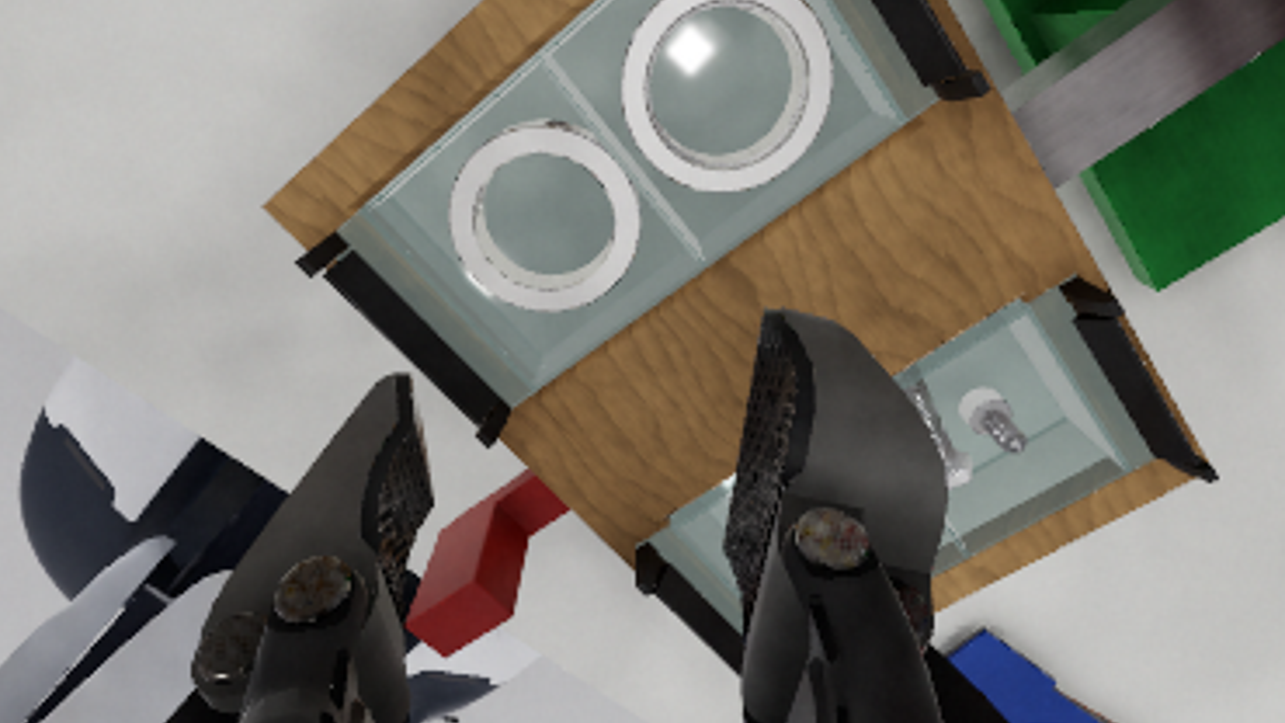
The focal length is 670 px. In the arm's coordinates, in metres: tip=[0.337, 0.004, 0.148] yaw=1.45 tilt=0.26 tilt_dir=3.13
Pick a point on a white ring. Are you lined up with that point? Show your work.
White ring: pixel (567, 144)
Spot straight below the gripper: (598, 287)
Error right in the picture ≈ -0.008 m
Error up in the picture ≈ 0.037 m
Picture right, in the arm's axes = (cos(yaw), sin(yaw)) = (cos(1.45), sin(1.45)) = (0.121, 0.993)
Picture up, in the arm's axes = (-sin(yaw), cos(yaw)) = (-0.993, 0.121)
Move = error right · picture right + error up · picture up = -0.008 · (0.121, 0.993) + 0.037 · (-0.993, 0.121) = (-0.038, -0.003) m
New position = tip + move = (0.337, 0.004) + (-0.038, -0.003) = (0.299, 0.001) m
Length of the move = √((-0.038)² + (-0.003)²) = 0.038 m
Lined up (within 0.02 m)? 0.038 ≥ 0.02, so no
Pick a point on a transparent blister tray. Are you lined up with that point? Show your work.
Transparent blister tray: pixel (1071, 436)
Spot straight below the gripper: (598, 287)
Error right in the picture ≈ 0.144 m
Error up in the picture ≈ -0.054 m
Picture right, in the arm's axes = (cos(yaw), sin(yaw)) = (cos(1.45), sin(1.45)) = (0.121, 0.993)
Picture up, in the arm's axes = (-sin(yaw), cos(yaw)) = (-0.993, 0.121)
Move = error right · picture right + error up · picture up = 0.144 · (0.121, 0.993) + (-0.054) · (-0.993, 0.121) = (0.071, 0.136) m
New position = tip + move = (0.337, 0.004) + (0.071, 0.136) = (0.408, 0.140) m
Length of the move = √(0.071² + 0.136²) = 0.153 m
Lined up (within 0.02 m)? 0.153 ≥ 0.02, so no
